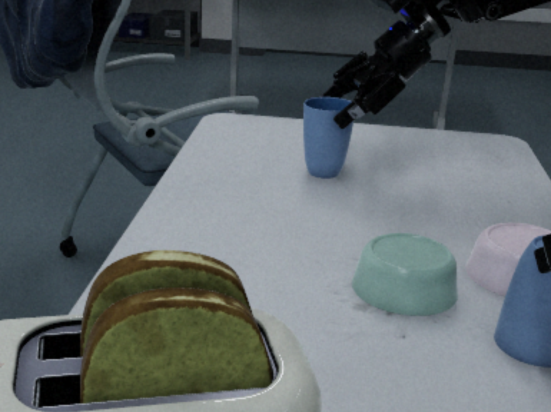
> Distance to the blue cup at 321,115 exceeds distance to the green bowl at 421,269 by how much?
(A) 56cm (B) 30cm
(B)
> Could you tell me how far apart the blue cup at 321,115 and the green bowl at 421,269 really are?
(A) 17cm (B) 79cm (C) 37cm (D) 170cm
(C)
> Can you estimate how far pixel 493,251 is from pixel 505,355?
(A) 59cm (B) 29cm (C) 15cm (D) 7cm
(C)
> Is the bread slice at 185,319 set back farther from the camera than pixel 505,355?
(A) No (B) Yes
(A)
> At what distance from the camera does pixel 498,186 appear?
(A) 55cm (B) 113cm (C) 27cm (D) 230cm
(B)
